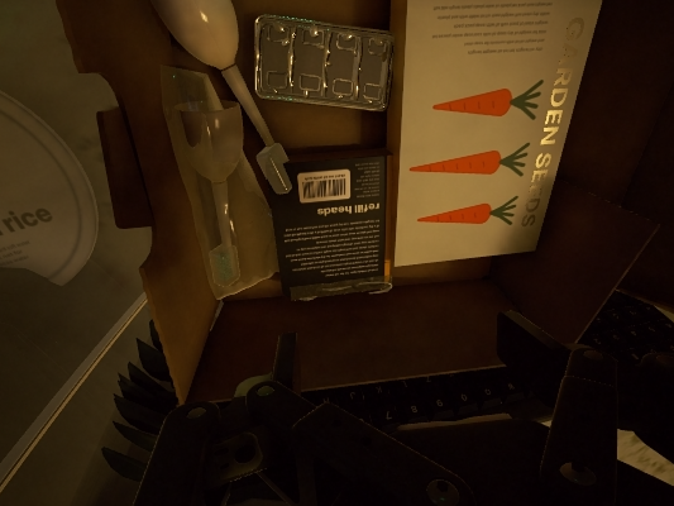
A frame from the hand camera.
Q1. Distance of the spot at <572, 325> from the lens, in centimetres?
A1. approx. 24.0 cm

Q2. need distance the small black carton at <326, 195> to the clear blade tray at <347, 63>
Give it in centimetres.
A2. approx. 7.9 cm

Q3. How far from the camera would you say the small black carton at <326, 195> is, in centimetres?
A3. approx. 24.3 cm

Q4. Depth to the clear blade tray at <347, 63>, please. Give it in centimetres.
A4. approx. 21.4 cm

Q5. Depth reading at the spot at <519, 61>, in centimetres?
A5. approx. 20.8 cm

